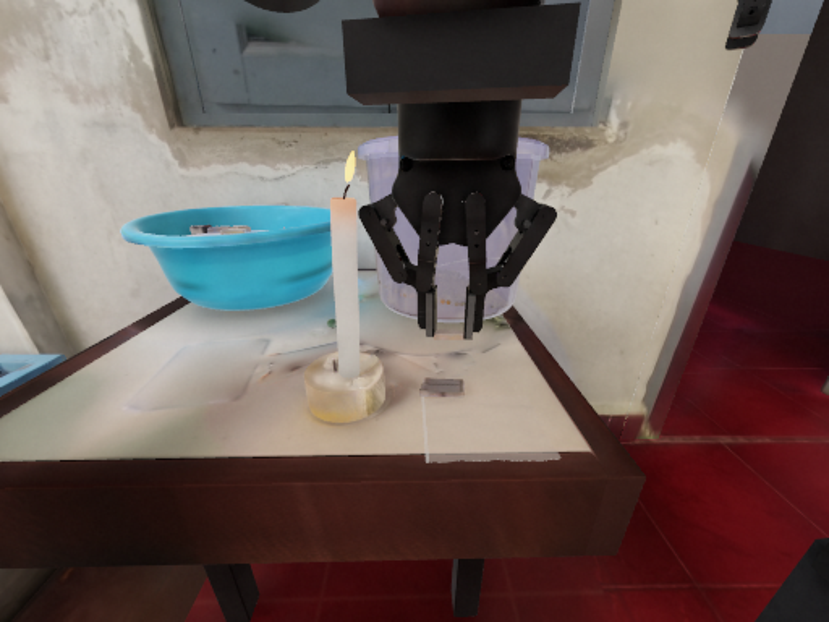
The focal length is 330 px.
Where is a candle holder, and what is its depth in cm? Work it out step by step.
Location: (339, 397)
Endpoints: (344, 193), (344, 422)
Apparent size = 422 - 193 = 229 px
Real size ≈ 13.9 cm
Distance = focal length · real size / apparent size = 330 · 13.9 / 229 = 20.0 cm
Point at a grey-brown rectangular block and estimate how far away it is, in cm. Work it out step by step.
Location: (426, 387)
Endpoints: (420, 387), (464, 387)
Apparent size = 464 - 420 = 44 px
Real size ≈ 3.2 cm
Distance = focal length · real size / apparent size = 330 · 3.2 / 44 = 24.0 cm
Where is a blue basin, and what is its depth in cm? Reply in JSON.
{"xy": [301, 250], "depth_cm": 36.7}
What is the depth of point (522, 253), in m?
0.218
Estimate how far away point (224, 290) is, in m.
0.351
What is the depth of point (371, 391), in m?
0.213
